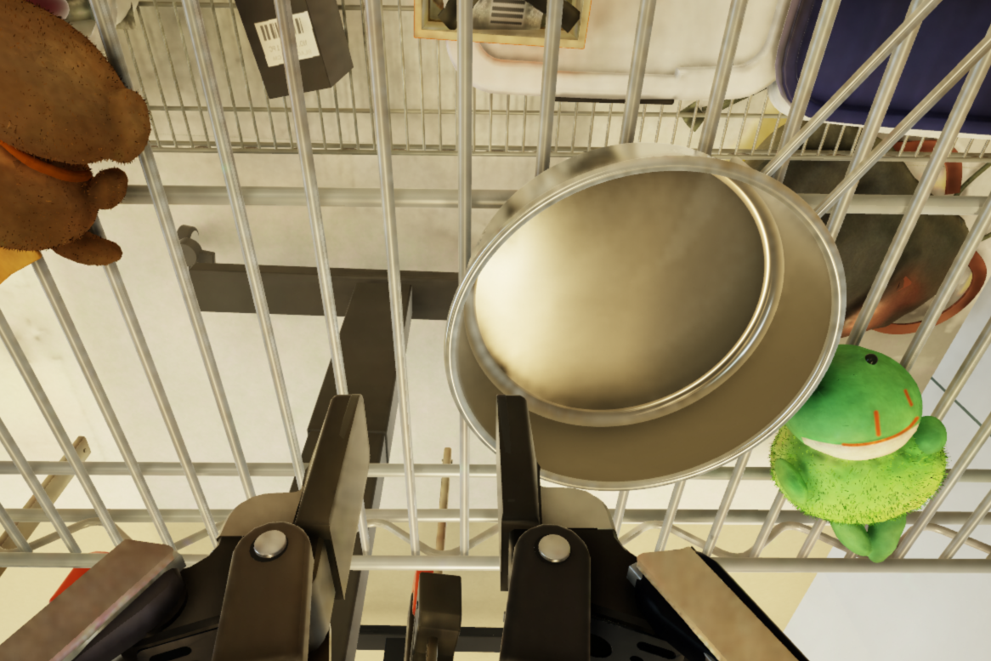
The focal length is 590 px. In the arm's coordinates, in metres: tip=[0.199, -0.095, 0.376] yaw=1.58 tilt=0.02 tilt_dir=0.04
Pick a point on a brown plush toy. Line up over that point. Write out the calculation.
Brown plush toy: at (3, 139)
Going straight down, the gripper lands at: (464, 69)
Error right in the image ≈ -0.087 m
Error up in the image ≈ 0.057 m (measured parallel to the ground, though from here the point appears below the landing spot)
Image right, in the arm's axes = (cos(yaw), sin(yaw)) = (cos(1.58), sin(1.58)) = (-0.009, 1.000)
Image up, in the arm's axes = (-sin(yaw), cos(yaw)) = (-1.000, -0.009)
Move = error right × image right + error up × image up = -0.087 × (-0.009, 1.000) + 0.057 × (-1.000, -0.009) = (-0.056, -0.088) m
New position = tip + move = (0.199, -0.095) + (-0.056, -0.088) = (0.143, -0.183) m
Length of the move = √((-0.056)² + (-0.088)²) = 0.104 m
Lined up already (within 0.02 m)? 0.104 ≥ 0.02, so no
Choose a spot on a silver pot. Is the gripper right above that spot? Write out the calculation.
Silver pot: at (669, 269)
Going straight down, the gripper lands at: (464, 69)
Error right in the image ≈ 0.064 m
Error up in the image ≈ 0.017 m (measured parallel to the ground, though from here the point appears below the landing spot)
Image right, in the arm's axes = (cos(yaw), sin(yaw)) = (cos(1.58), sin(1.58)) = (-0.009, 1.000)
Image up, in the arm's axes = (-sin(yaw), cos(yaw)) = (-1.000, -0.009)
Move = error right × image right + error up × image up = 0.064 × (-0.009, 1.000) + 0.017 × (-1.000, -0.009) = (-0.018, 0.064) m
New position = tip + move = (0.199, -0.095) + (-0.018, 0.064) = (0.181, -0.031) m
Length of the move = √((-0.018)² + 0.064²) = 0.066 m
Lined up (within 0.02 m)? 0.066 ≥ 0.02, so no
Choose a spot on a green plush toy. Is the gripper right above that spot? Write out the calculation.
Green plush toy: at (876, 471)
Going straight down, the gripper lands at: (464, 69)
Error right in the image ≈ 0.127 m
Error up in the image ≈ -0.034 m
Image right, in the arm's axes = (cos(yaw), sin(yaw)) = (cos(1.58), sin(1.58)) = (-0.009, 1.000)
Image up, in the arm's axes = (-sin(yaw), cos(yaw)) = (-1.000, -0.009)
Move = error right × image right + error up × image up = 0.127 × (-0.009, 1.000) + (-0.034) × (-1.000, -0.009) = (0.033, 0.127) m
New position = tip + move = (0.199, -0.095) + (0.033, 0.127) = (0.232, 0.032) m
Length of the move = √(0.033² + 0.127²) = 0.131 m
Lined up (within 0.02 m)? 0.131 ≥ 0.02, so no
